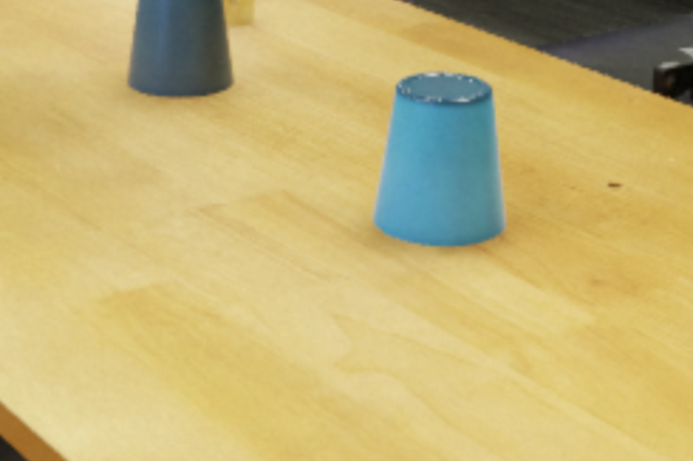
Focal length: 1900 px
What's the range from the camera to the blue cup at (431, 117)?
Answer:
41.9 in
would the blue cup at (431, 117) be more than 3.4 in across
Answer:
no
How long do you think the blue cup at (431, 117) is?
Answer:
4.1 in
